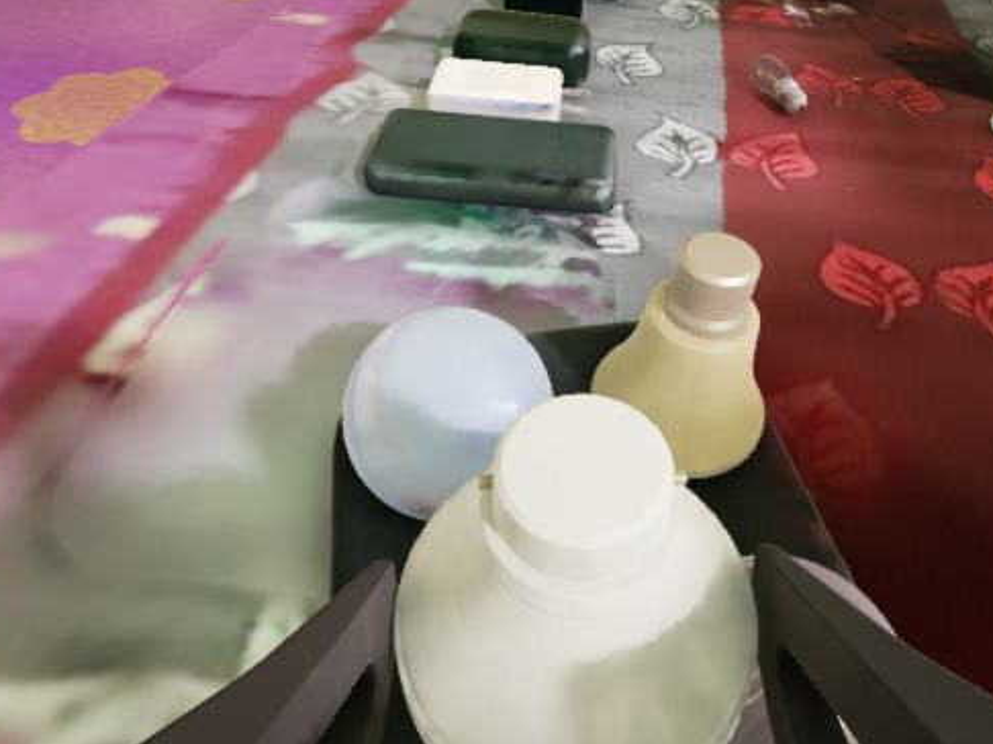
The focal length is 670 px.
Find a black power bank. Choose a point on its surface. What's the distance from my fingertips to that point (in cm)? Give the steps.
Where the fingertips would meet: at (573, 581), depth ~ 11.2 cm
Black power bank: at (575, 174), depth ~ 33.5 cm
Ahead = object depth - fingertip depth = 33.5 - 11.2 = 22.3 cm
Right of the fingertips ~ 0.4 cm
Down from the fingertips ~ -11.7 cm
Distance = sqrt(ahead**2 + right**2 + down**2) = sqrt(22.3**2 + 0.4**2 + (-11.7)**2) = 25.2 cm
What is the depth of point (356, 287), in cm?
29.0
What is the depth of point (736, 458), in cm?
20.1
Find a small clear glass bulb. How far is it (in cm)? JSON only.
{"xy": [783, 95], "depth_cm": 42.8}
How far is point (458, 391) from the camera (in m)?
0.167
